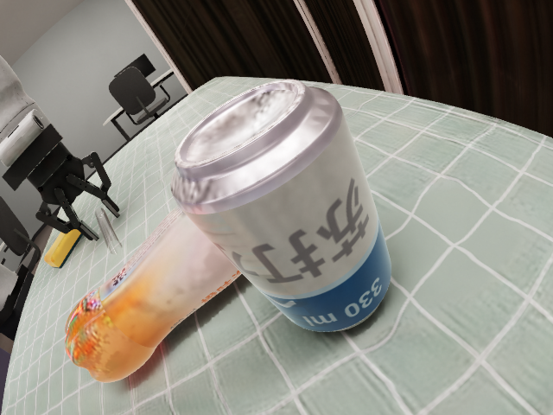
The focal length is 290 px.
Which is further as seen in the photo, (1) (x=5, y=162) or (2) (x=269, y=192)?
(1) (x=5, y=162)

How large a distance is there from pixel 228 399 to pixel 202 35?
990 mm

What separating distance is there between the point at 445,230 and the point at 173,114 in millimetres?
805

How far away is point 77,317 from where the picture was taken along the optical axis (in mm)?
150

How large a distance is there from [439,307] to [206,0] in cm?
99.9

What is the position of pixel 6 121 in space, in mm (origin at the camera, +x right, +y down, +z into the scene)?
(-341, -109, 237)

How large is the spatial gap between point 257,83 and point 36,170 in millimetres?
442

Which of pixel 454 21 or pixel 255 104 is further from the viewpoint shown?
pixel 454 21

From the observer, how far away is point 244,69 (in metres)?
0.913

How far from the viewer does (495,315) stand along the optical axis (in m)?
0.100

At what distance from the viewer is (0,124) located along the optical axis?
233 mm

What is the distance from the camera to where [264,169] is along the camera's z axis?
0.070 m

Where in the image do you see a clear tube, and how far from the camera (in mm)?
(104, 223), 372 mm

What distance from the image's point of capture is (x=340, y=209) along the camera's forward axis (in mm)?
83

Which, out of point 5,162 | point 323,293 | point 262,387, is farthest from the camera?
point 5,162

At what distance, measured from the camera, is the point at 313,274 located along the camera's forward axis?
0.306 feet

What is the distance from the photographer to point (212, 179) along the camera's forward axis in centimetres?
7.5

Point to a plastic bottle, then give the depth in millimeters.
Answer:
(138, 297), 156 millimeters

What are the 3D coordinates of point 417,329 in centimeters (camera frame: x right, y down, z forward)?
(6.8, 5.9, 11.8)
